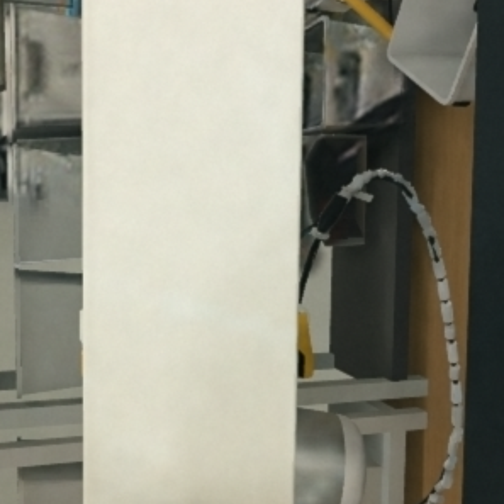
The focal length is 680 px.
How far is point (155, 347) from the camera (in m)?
0.189
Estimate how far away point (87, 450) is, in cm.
19.1
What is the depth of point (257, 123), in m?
0.185
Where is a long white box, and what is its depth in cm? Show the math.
Position in the image: (187, 228)
Opposite edges: (83, 294), (298, 294)
Apparent size = 298 - 83 = 215 px
Physical size ~ 6.0 cm
Distance from the camera = focal length * physical size / apparent size = 680 * 6.0 / 215 = 19.0 cm
